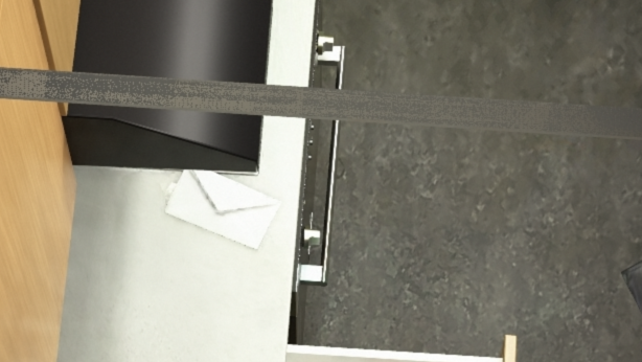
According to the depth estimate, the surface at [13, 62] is 2.63 metres from the camera.
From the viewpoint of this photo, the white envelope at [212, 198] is 3.79 metres away.
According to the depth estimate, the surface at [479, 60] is 4.86 metres from the camera.
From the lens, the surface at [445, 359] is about 3.78 metres away.
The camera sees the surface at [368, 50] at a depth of 4.86 metres.
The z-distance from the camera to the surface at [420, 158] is 4.77 metres.
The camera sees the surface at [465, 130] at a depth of 4.80 metres.
